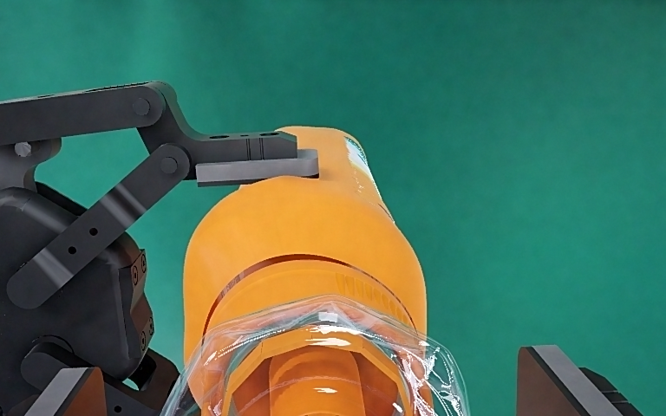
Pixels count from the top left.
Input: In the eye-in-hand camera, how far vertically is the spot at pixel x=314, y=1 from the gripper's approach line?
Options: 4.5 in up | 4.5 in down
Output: 4.5 in up
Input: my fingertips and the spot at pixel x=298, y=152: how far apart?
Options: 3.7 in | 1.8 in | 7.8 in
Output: 3.7 in
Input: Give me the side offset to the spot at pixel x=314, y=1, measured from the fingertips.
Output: 0.4 in to the right.
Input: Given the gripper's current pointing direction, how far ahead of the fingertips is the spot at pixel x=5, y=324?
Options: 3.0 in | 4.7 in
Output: 3.0 in
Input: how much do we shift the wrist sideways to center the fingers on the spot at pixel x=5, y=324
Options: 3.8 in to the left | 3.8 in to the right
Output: 3.8 in to the left
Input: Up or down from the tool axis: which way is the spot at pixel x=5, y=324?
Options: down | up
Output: down
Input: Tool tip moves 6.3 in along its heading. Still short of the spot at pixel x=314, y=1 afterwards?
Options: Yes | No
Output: Yes
